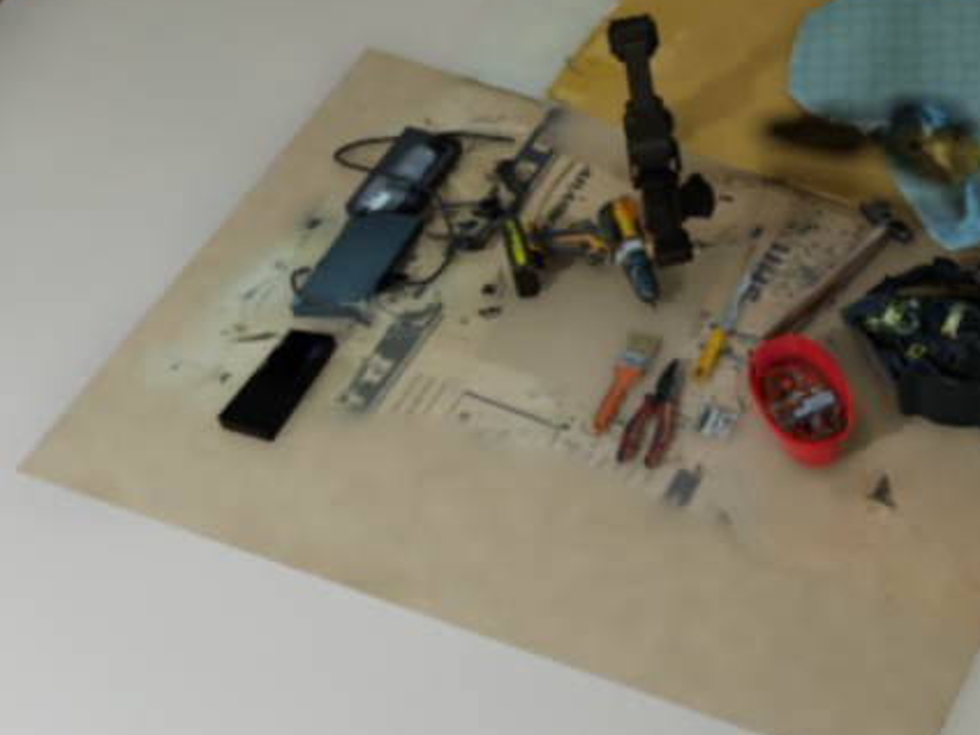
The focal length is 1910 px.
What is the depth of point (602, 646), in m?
2.869
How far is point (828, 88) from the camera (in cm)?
352.7
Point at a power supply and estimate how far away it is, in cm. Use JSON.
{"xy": [421, 153], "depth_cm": 351.5}
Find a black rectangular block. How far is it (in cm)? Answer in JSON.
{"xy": [280, 366], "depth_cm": 323.9}
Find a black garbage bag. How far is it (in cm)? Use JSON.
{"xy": [877, 338], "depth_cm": 304.5}
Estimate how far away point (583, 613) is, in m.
2.908
